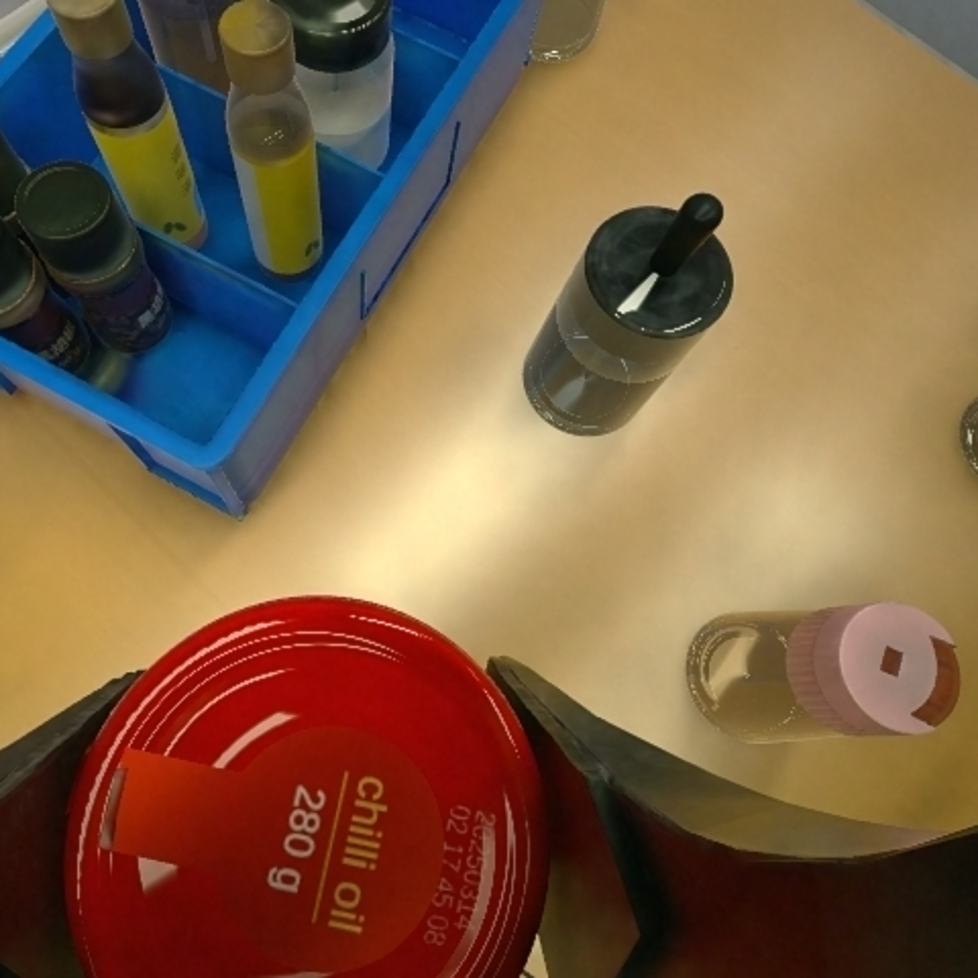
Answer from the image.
Operator: Compared with the jaws, is the black lid clear container at <679, 278> on the left or the right? Return JSON.
Robot: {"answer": "right"}
Operator: With 0.6 meters more along my pointing direction, would I still be short of the dark bottle at <131, 322>? Return JSON.
Robot: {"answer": false}
Operator: Relative to my fingertips, how far to the side is the yellow label bottle at <135, 98>, in meters? Return JSON. Use signs: + is right.
Robot: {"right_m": -0.076}
Operator: The dark bottle at <131, 322> right of the gripper? Return JSON.
Robot: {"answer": false}
